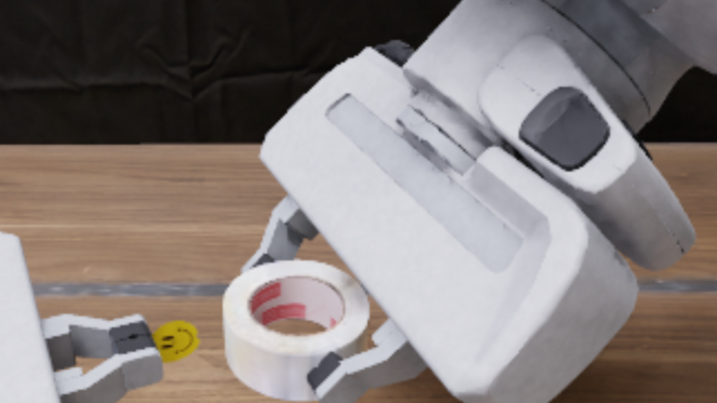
Is the spot at (464, 10) or the spot at (263, 94) the nearer one?
[a] the spot at (263, 94) [b] the spot at (464, 10)
Answer: b
Compute the depth of the white roll seen at (286, 379) in camera coordinates.
[a] 15.0 centimetres [b] 7.1 centimetres [c] 31.5 centimetres [d] 3.4 centimetres
Answer: c
Now determine: the spot at (114, 375) or the spot at (624, 386), which is farther from the camera?
[a] the spot at (624, 386) [b] the spot at (114, 375)
Answer: a
Please identify which of the spot at (183, 381) and the spot at (493, 99) is nearest the camera.
[a] the spot at (493, 99) [b] the spot at (183, 381)
Answer: a
